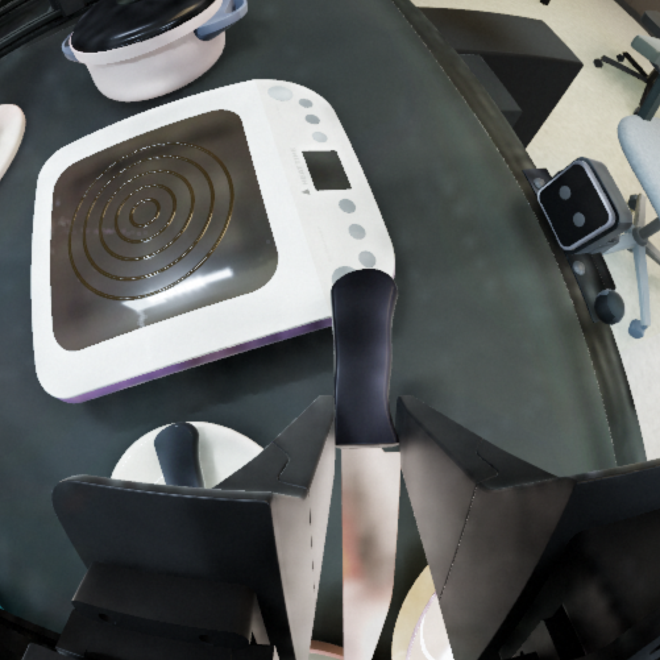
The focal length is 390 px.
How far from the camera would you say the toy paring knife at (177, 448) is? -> About 15.2 cm from the camera.
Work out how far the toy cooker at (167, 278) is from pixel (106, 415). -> About 8.2 cm.
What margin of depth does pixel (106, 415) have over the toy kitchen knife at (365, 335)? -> Around 6.2 cm deeper.
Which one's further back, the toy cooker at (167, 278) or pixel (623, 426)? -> Looks like pixel (623, 426).
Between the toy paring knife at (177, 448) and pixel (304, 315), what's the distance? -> Approximately 7.9 cm.
